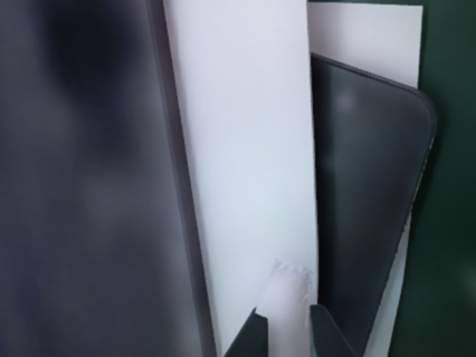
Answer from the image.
In the camera on the hand, the white sheet at 336,26 is how much up or down from the gripper center line?
A: down: 60 mm
B: up: 60 mm
B: up: 60 mm

Can you tell how far the white sheet at 336,26 is from the camera?
A: 200 mm
B: 102 mm
C: 52 mm
D: 390 mm
B: 102 mm

Sideways adjustment for the white sheet at 336,26? In millimetres, please.
Right: 10 mm

